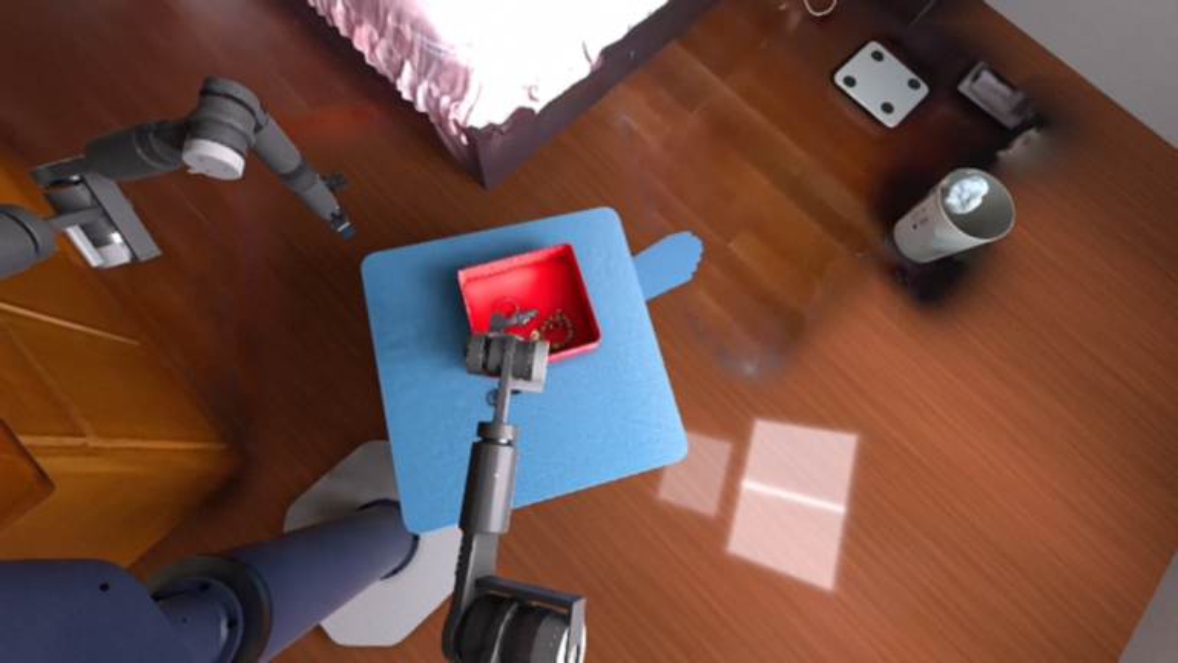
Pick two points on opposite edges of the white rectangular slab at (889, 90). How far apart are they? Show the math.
Actual span: about 31.1 cm
Opposite edges: (852, 58), (911, 109)
Apparent span = sqrt((911 - 852)^2 + (109 - 58)^2) = 78 px
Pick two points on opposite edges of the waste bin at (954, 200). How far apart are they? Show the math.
Actual span: about 23.1 cm
Opposite edges: (939, 182), (961, 249)
Apparent span = sqrt((961 - 939)^2 + (249 - 182)^2) = 71 px
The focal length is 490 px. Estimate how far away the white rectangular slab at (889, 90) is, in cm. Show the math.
Distance from the camera = focal length * actual span / apparent span = 490 * 31.1 / 78 = 195.4 cm
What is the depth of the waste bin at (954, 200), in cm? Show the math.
Distance from the camera = focal length * actual span / apparent span = 490 * 23.1 / 71 = 159.4 cm
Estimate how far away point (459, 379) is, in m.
1.028
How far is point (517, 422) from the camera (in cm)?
101.6
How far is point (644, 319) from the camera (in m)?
1.096
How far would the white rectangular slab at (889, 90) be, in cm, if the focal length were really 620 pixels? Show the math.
Distance from the camera = focal length * actual span / apparent span = 620 * 31.1 / 78 = 247.2 cm
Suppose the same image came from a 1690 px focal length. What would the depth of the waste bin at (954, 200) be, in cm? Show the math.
Distance from the camera = focal length * actual span / apparent span = 1690 * 23.1 / 71 = 549.8 cm
